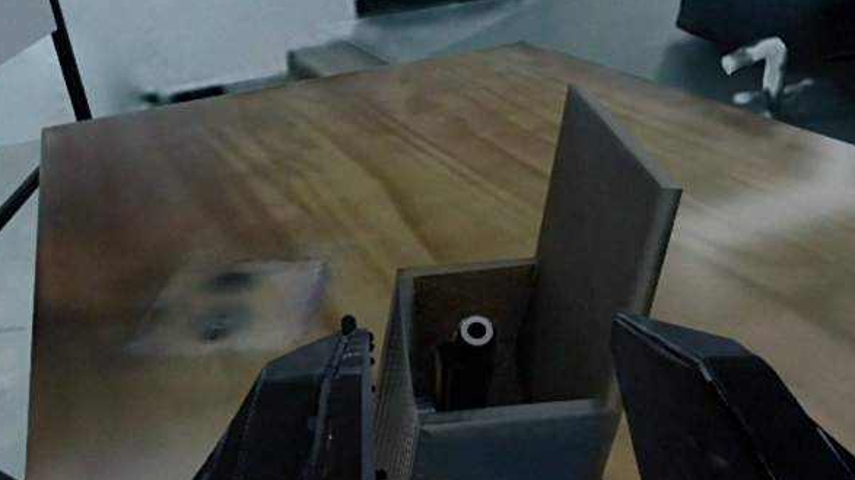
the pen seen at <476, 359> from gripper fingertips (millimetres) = 59
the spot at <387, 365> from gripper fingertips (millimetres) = 155
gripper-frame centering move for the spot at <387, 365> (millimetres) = left 16 / down 93
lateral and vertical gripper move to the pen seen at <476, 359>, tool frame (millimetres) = right 5 / down 37
